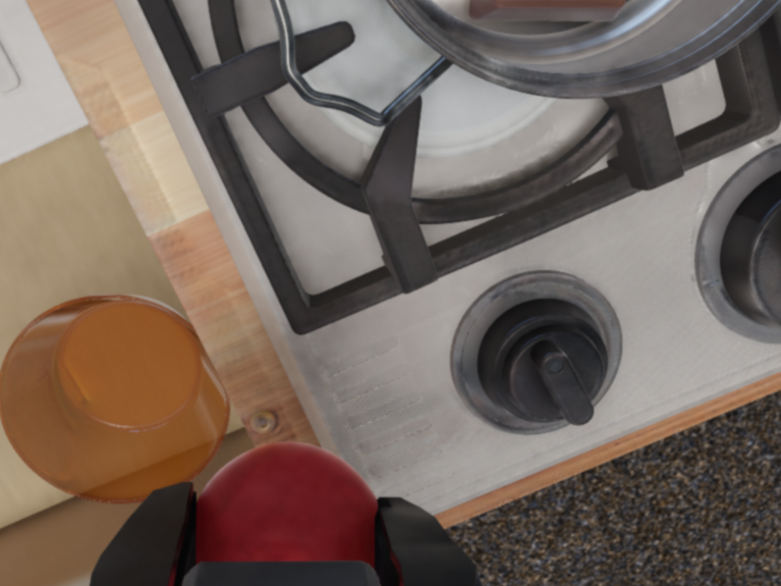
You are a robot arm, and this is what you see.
**Question:** What's nearer the fingertips, the orange bowl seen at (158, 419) or the stove knob seen at (541, 365)?
**Answer:** The stove knob

